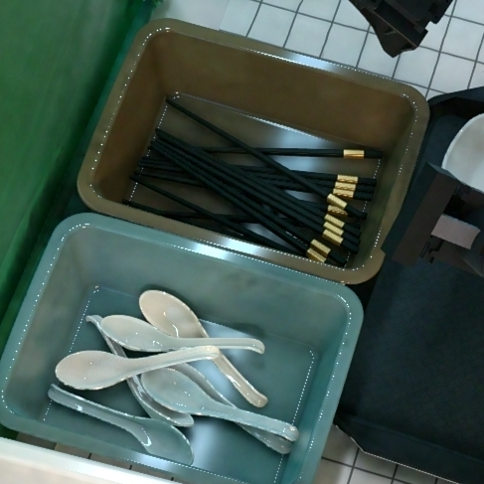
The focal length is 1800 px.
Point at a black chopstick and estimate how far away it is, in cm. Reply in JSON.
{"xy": [242, 188], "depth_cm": 181.8}
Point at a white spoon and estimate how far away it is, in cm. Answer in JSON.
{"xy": [159, 381], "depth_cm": 172.2}
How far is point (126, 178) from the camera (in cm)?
181.5
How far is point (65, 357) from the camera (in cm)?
174.5
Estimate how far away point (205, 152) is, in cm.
183.6
